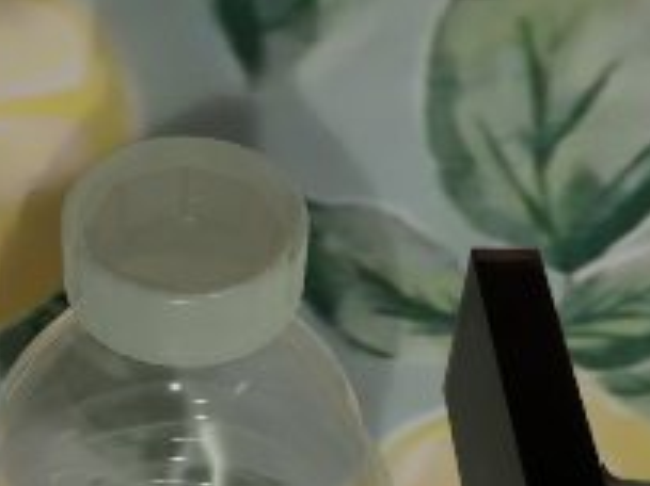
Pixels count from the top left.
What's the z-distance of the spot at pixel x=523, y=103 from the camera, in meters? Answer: ~0.194 meters
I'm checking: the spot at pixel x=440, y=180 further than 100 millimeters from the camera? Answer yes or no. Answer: yes
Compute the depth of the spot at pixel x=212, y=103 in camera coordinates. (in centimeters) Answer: ~18.9 centimeters
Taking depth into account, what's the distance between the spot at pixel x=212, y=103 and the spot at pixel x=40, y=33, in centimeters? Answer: ~2.5 centimeters
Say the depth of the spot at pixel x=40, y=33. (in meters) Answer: ~0.180 meters
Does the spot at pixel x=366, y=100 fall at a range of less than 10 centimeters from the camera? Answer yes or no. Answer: no
